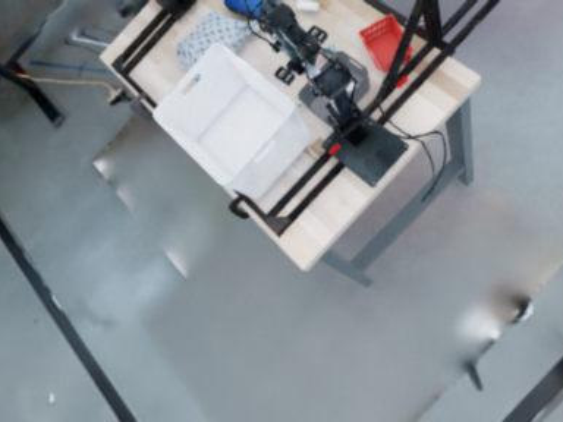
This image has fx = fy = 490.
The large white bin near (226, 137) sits 1.6m from the camera.
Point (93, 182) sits 2.9m from the camera.
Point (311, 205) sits 1.5m from the camera.
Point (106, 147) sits 3.0m from the camera.
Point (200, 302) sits 2.4m from the camera.
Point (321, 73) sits 1.1m from the camera.
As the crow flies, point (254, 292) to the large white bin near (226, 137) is 1.0m.
